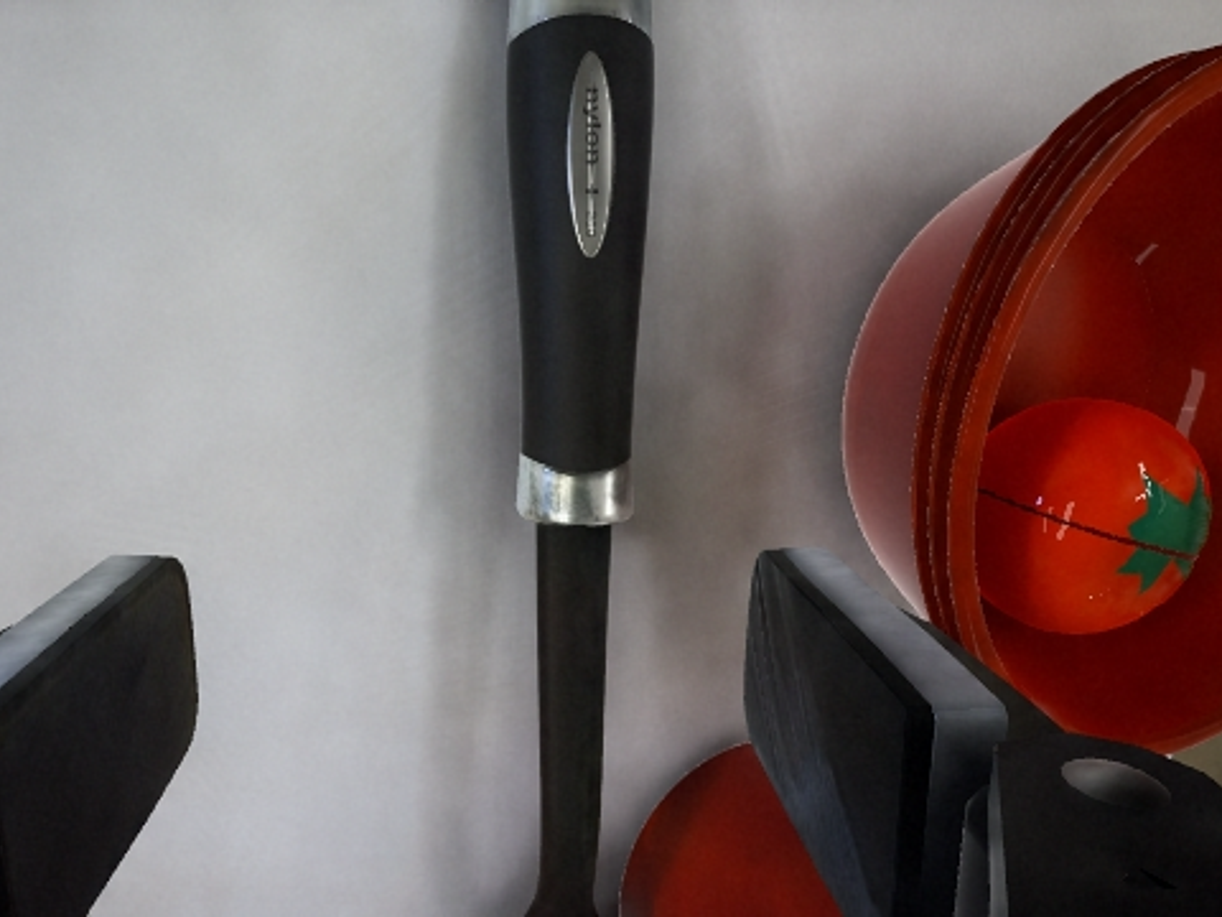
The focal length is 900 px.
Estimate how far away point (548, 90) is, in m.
0.172
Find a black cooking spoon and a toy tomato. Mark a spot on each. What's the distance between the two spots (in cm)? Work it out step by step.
Black cooking spoon: at (568, 497), depth ≈ 17.9 cm
Toy tomato: at (1108, 520), depth ≈ 20.2 cm
Gap in the image plane ≈ 12.3 cm
Depth gap = 20.2 - 17.9 = 2.3 cm
Distance = sqrt(gap in the image plane^2 + depth gap^2) = sqrt(12.3^2 + 2.3^2) = 12.5 cm
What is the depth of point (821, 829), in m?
0.074
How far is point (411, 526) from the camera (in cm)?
20.1
